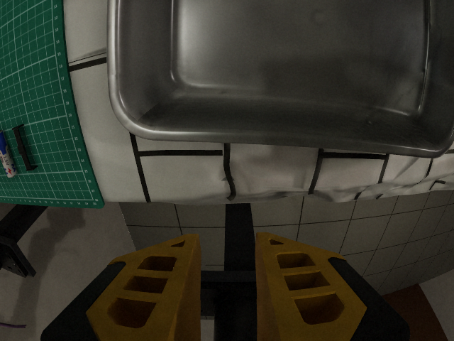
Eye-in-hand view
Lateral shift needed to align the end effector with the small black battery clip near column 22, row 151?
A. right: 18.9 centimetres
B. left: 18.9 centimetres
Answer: B.
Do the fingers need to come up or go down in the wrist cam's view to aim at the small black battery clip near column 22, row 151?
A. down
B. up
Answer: B.
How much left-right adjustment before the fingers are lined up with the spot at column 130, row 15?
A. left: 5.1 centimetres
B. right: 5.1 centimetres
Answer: A.
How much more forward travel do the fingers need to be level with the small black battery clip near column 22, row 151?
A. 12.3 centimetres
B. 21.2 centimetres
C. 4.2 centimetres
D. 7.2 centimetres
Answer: D.
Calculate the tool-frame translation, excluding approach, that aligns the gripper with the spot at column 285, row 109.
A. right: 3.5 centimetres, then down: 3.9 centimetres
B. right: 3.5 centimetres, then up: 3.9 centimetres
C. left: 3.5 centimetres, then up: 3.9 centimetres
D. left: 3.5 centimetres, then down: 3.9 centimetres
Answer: B.
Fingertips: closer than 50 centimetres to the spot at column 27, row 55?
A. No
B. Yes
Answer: B.
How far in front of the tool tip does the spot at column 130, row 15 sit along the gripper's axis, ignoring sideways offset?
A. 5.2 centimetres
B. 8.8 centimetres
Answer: A.
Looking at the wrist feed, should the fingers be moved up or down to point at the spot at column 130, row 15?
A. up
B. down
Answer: A.
